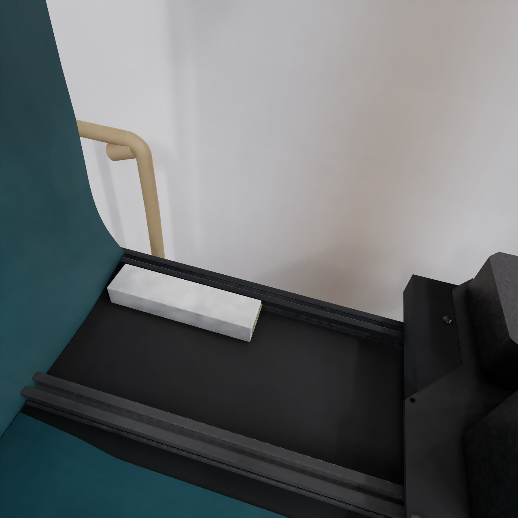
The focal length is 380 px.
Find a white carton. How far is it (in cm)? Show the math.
Position in the image: (190, 311)
Edges: (112, 280), (256, 321)
Span in pixels = √((256 - 112)² + (321 - 280)²) = 150 px
True span ≈ 14.6 cm
Distance = focal length · true span / span in pixels = 380 · 14.6 / 150 = 37.0 cm
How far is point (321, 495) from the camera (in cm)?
27.2
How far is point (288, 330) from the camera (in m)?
0.378
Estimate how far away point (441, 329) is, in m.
0.339
